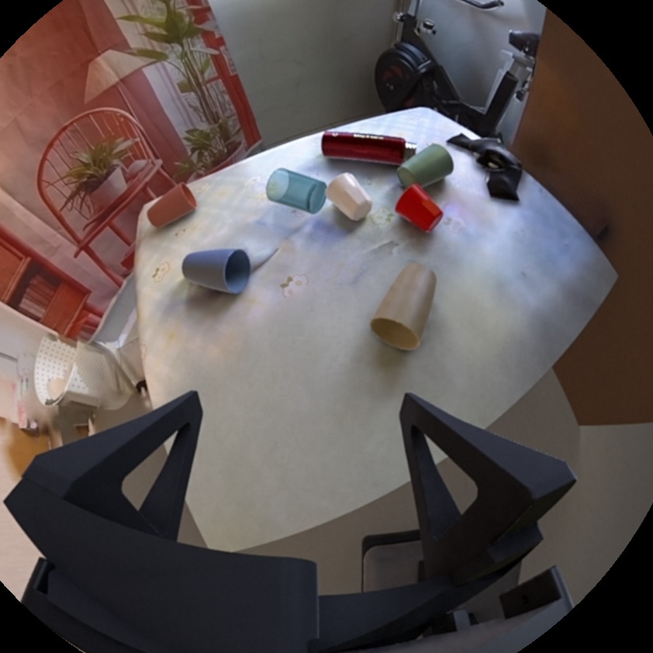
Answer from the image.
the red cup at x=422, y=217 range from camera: 40 centimetres
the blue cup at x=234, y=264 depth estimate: 44 centimetres
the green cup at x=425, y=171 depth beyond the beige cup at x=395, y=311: 11 centimetres
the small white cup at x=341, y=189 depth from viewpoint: 42 centimetres
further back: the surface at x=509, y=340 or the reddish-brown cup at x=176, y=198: the reddish-brown cup at x=176, y=198
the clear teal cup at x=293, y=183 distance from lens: 43 centimetres
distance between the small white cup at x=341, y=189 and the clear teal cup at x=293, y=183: 8 centimetres
